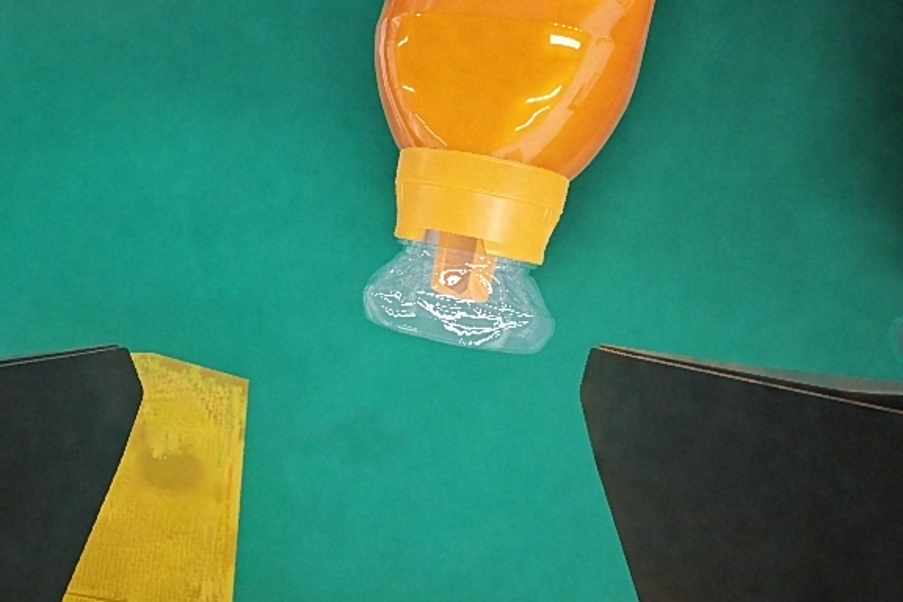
* **the clear cap seen at (428,300) horizontal side vs hand:** right
* **the surface at (201,179) L-R distance from jaws:** left by 3.2 inches
* **L/R of the surface at (540,275) w.r.t. gripper:** right
* **TCP lateral offset to the surface at (524,447):** right by 2.1 inches
